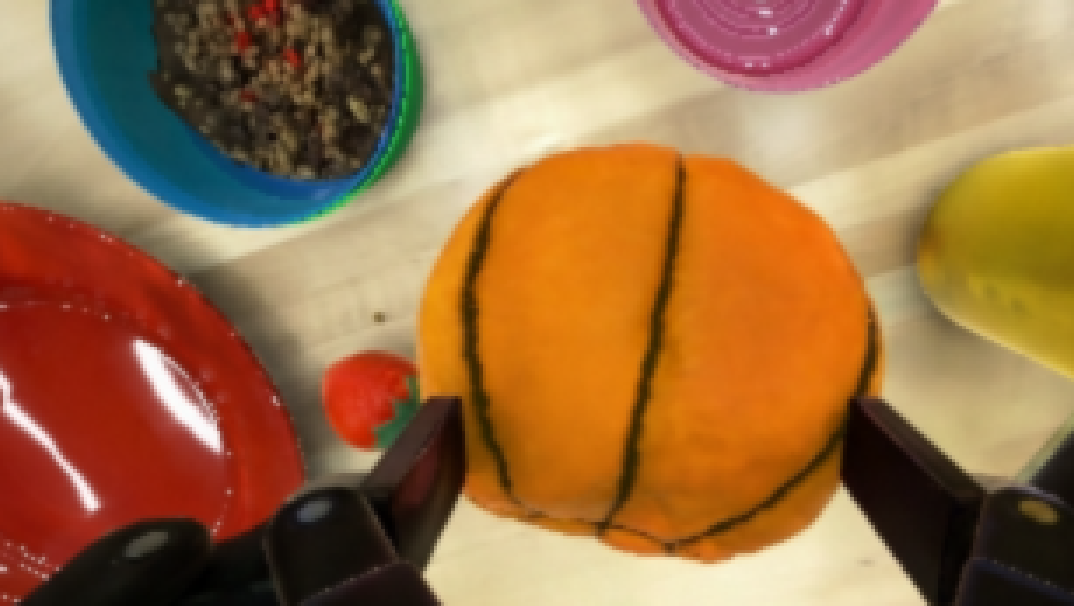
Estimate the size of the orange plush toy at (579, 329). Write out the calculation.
True size ~ 10.4 cm
Edge pixels: (416, 287), (850, 400)
Size in pixels = sqrt((850 - 416)**2 + (400 - 287)**2) = 448 px
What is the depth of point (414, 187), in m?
0.241
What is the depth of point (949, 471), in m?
0.085
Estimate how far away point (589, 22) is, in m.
0.224
